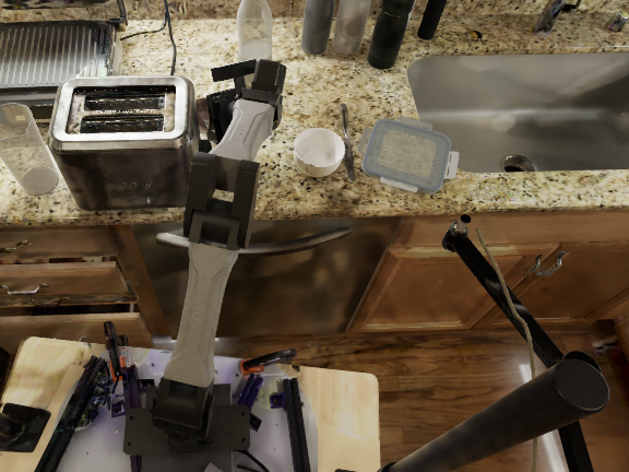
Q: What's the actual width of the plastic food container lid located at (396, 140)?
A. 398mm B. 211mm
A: B
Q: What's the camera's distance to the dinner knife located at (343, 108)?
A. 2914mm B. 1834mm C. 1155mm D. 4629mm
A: C
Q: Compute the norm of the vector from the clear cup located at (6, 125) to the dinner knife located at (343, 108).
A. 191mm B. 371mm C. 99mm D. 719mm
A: D
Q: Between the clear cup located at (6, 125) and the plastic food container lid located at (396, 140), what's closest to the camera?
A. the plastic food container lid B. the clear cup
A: B
